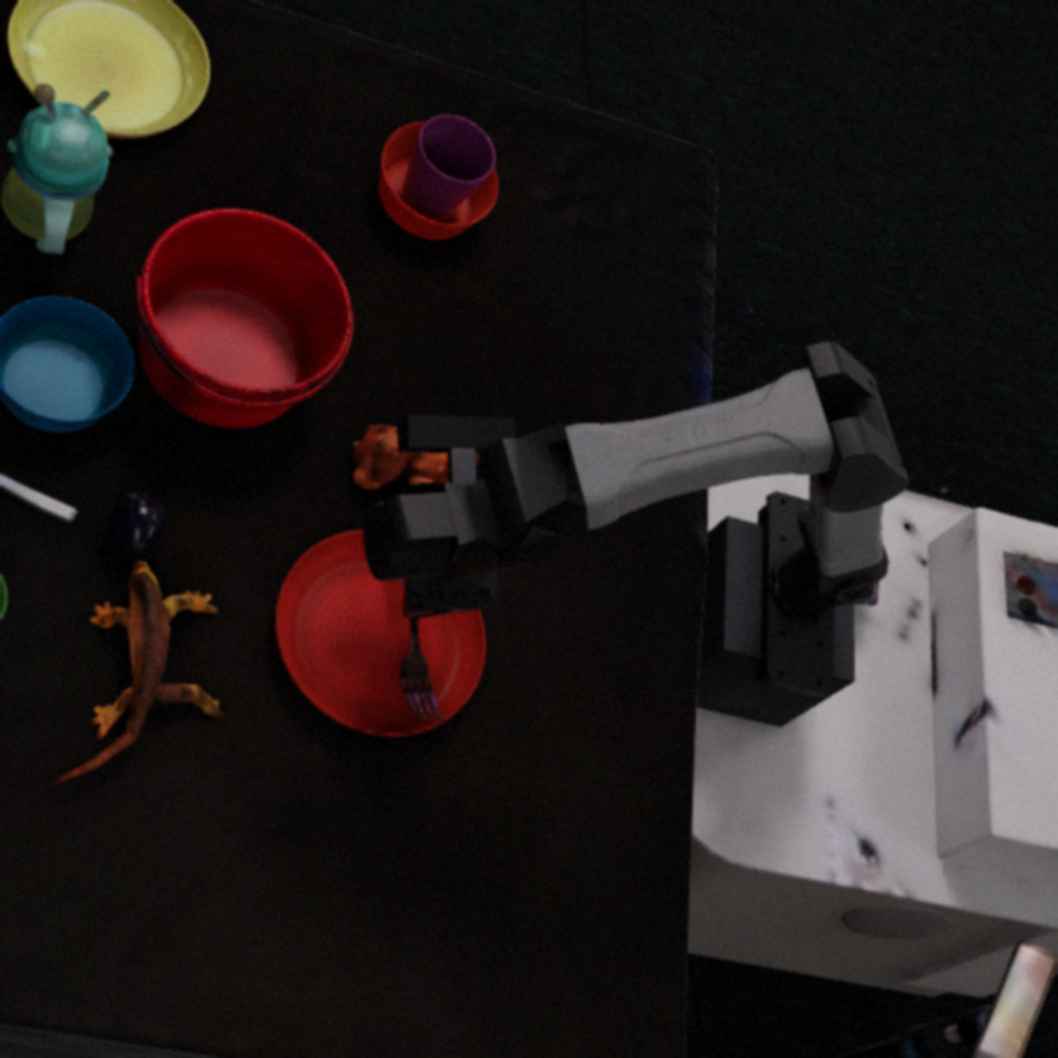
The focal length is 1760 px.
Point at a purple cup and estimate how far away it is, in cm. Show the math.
Location: (440, 190)
Edges: (416, 142), (472, 193)
Size in pixels = sqrt((472 - 416)**2 + (193 - 142)**2) = 76 px
Real size ~ 7.0 cm
Distance = focal length * real size / size in pixels = 1760 * 7.0 / 76 = 162.1 cm
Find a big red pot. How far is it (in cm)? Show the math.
Location: (204, 298)
Edges: (244, 210), (244, 428)
Size in pixels = 428 - 210 = 218 px
Real size ~ 18.5 cm
Distance = focal length * real size / size in pixels = 1760 * 18.5 / 218 = 149.4 cm
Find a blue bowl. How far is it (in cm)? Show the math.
Location: (71, 367)
Edges: (66, 297), (66, 433)
Size in pixels = 433 - 297 = 136 px
Real size ~ 11.5 cm
Distance = focal length * real size / size in pixels = 1760 * 11.5 / 136 = 148.8 cm
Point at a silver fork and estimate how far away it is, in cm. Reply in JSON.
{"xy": [417, 671], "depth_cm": 147.0}
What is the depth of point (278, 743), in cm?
141.9
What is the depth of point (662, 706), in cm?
157.4
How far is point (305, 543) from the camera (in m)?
1.502
